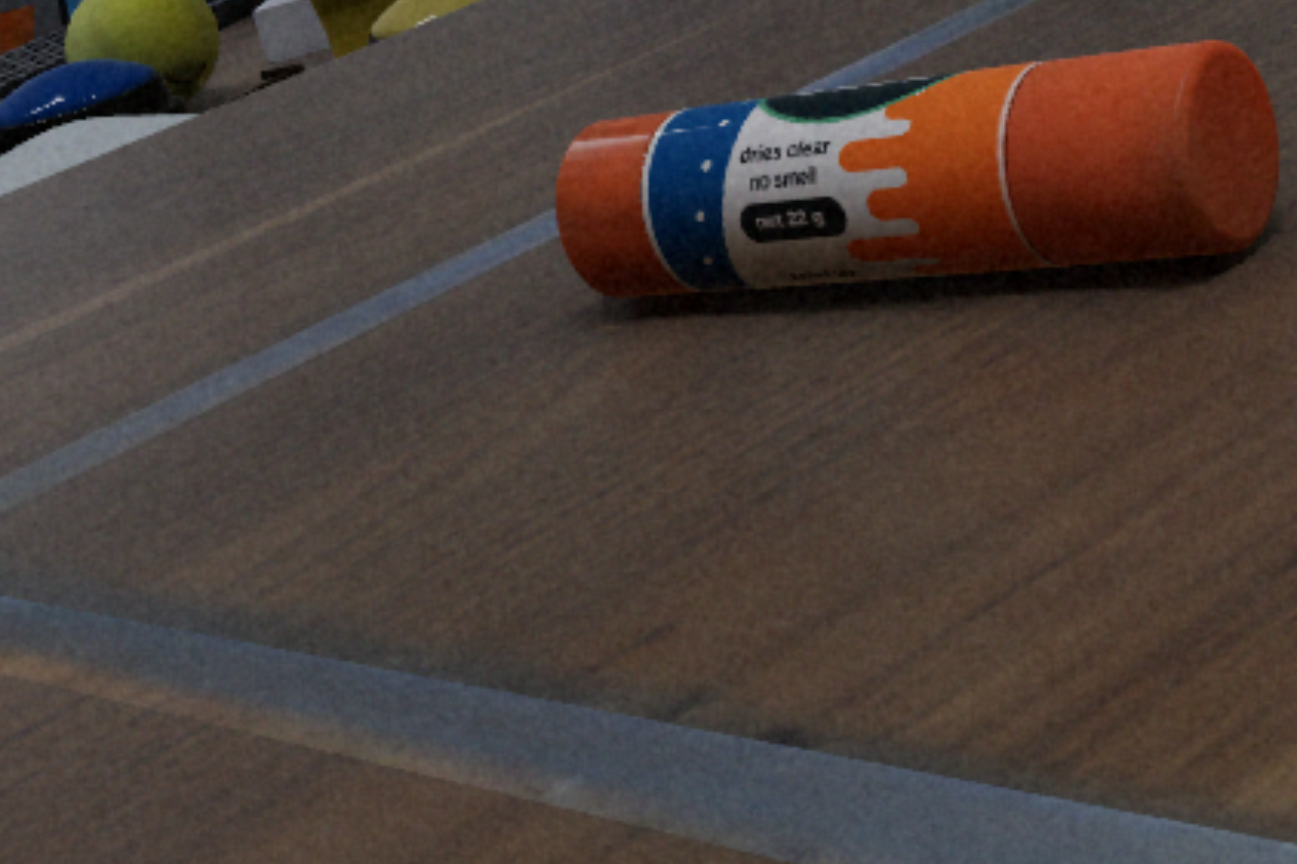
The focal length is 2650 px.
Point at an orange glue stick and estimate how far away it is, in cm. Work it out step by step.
Position in the image: (757, 170)
Opposite edges: (793, 95), (815, 282)
Span in pixels = sqrt((815 - 793)**2 + (282 - 95)**2) = 188 px
True span ~ 2.7 cm
Distance = focal length * true span / span in pixels = 2650 * 2.7 / 188 = 38.1 cm
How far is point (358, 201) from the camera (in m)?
0.548
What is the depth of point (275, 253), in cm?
52.1
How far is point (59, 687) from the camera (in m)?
0.311
